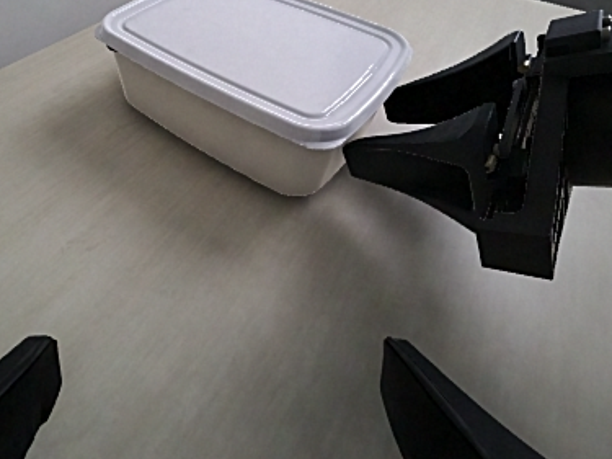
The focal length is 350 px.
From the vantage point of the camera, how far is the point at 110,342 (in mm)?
154

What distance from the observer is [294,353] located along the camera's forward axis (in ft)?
0.57

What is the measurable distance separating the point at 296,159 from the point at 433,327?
0.11 metres

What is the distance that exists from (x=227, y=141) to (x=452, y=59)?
26.2 cm

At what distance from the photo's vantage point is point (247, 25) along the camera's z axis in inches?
8.31

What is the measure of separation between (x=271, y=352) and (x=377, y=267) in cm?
7.5

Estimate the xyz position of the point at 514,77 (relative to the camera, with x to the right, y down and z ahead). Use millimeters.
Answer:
(103, -80, 195)

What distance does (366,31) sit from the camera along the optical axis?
0.23 meters

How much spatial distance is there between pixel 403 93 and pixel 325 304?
0.14 metres

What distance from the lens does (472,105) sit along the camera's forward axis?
0.21 metres

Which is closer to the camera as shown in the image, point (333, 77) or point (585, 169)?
point (585, 169)

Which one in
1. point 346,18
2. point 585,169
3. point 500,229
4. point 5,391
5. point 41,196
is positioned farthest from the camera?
point 346,18

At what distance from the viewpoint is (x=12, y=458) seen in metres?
0.08

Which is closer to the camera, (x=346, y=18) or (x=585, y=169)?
(x=585, y=169)

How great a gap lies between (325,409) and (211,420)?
48 mm

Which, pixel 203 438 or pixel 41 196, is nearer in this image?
pixel 203 438

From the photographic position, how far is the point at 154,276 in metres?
0.17

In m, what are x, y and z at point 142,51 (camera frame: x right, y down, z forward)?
(-0.096, -0.104, 0.174)

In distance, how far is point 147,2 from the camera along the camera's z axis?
20.9cm

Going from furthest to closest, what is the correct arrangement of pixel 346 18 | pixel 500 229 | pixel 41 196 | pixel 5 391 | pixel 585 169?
pixel 346 18 > pixel 41 196 > pixel 585 169 > pixel 500 229 > pixel 5 391

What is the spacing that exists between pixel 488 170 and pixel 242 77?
12.3 centimetres

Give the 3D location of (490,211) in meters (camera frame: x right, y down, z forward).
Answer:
(0.064, -0.009, 0.146)

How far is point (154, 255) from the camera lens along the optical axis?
180mm
